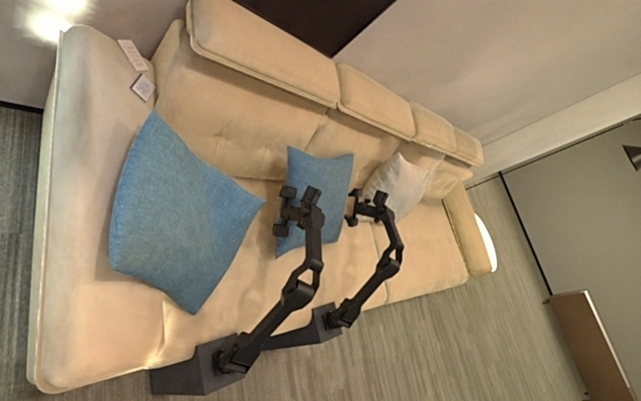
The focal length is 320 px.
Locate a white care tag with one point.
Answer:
(145, 87)

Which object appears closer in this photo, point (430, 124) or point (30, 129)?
point (30, 129)

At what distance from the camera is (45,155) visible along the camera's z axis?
1.007 metres

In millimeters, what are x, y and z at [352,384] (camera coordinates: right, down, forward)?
(190, 1081, 1907)

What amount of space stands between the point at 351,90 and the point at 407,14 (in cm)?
34.9

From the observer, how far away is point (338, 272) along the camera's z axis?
1.540 m

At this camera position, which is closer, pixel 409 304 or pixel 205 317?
pixel 205 317

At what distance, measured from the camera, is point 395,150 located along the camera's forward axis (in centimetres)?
175.7

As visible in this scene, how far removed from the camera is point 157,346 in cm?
81.2

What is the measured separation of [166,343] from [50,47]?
0.996 metres

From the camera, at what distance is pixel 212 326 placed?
104.3 cm

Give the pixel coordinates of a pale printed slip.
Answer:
[129,48]

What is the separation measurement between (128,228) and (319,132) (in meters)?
0.893

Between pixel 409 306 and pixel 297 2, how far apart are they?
90.81 inches

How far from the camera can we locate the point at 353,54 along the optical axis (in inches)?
54.83

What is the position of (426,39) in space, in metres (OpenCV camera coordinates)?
(0.462, -0.700, 1.411)

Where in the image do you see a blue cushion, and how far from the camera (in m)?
[207, 211], 0.901 m

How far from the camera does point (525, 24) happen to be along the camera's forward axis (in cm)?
146.9

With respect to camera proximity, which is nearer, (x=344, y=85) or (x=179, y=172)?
(x=179, y=172)

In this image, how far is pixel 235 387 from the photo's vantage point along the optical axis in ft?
4.705
